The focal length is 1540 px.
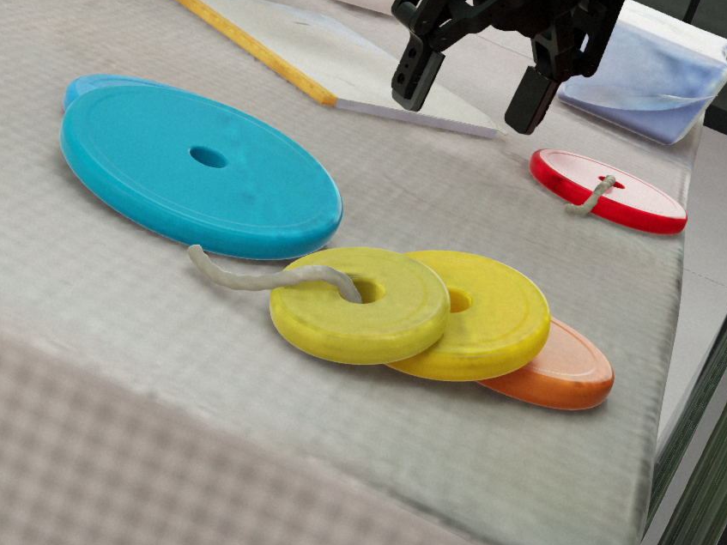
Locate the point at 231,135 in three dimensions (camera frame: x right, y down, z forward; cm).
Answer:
(-5.6, -5.8, 65.1)

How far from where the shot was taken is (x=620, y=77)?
1.13 m

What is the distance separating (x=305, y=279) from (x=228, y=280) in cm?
2.8

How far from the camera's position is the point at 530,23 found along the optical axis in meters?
0.88

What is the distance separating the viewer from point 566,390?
1.824 ft

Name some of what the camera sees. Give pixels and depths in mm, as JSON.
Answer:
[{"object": "olive yellow disc", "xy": [362, 315], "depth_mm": 526}, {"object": "teal disc", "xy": [166, 136], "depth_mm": 625}, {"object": "red disc", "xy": [620, 186], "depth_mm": 909}]

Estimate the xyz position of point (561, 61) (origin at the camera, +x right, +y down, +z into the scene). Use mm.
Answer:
(117, -125, 910)

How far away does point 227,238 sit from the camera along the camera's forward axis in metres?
0.58

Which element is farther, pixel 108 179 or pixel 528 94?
pixel 528 94

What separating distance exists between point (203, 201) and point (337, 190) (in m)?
0.07

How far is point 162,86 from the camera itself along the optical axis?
0.73 m

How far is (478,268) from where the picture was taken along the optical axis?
579 millimetres

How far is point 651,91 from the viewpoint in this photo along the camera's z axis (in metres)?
1.13

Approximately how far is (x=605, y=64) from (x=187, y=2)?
1.086ft

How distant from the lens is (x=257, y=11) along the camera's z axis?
102.0 cm

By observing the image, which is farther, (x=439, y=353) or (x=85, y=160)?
(x=85, y=160)

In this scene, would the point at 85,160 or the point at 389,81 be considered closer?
the point at 85,160

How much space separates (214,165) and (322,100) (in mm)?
244
